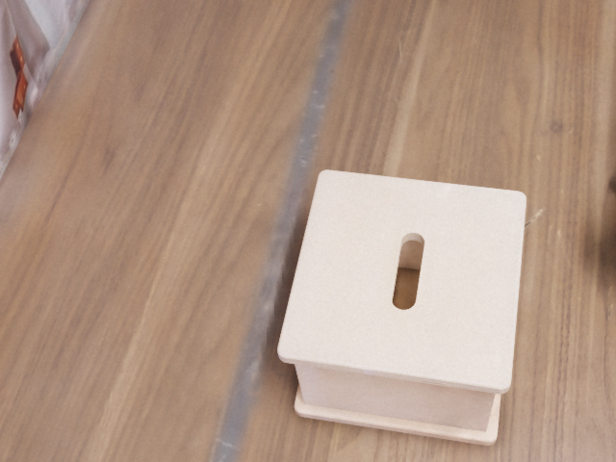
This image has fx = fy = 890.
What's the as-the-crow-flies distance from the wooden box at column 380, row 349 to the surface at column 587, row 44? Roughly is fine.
43cm
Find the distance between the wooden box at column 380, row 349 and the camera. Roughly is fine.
56cm
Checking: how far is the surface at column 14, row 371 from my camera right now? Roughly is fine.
70cm
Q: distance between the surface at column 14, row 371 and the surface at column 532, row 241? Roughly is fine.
43cm
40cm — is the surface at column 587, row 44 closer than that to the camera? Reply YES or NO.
NO
